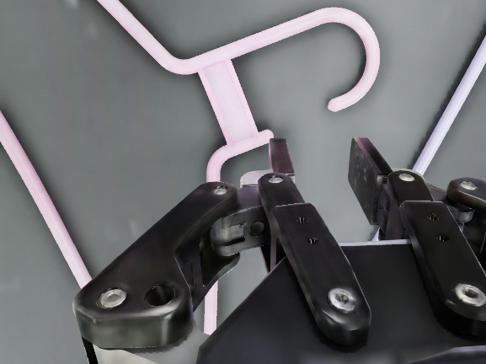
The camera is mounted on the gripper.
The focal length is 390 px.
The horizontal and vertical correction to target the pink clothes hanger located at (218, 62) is 0.045 m to the left and 0.034 m up.
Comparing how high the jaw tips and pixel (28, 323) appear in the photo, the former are higher.
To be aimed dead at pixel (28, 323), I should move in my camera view down.
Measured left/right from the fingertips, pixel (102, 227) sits 0.112 m to the left.
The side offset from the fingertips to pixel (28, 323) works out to 0.159 m to the left.
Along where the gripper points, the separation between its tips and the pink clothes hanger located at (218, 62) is 0.043 m.
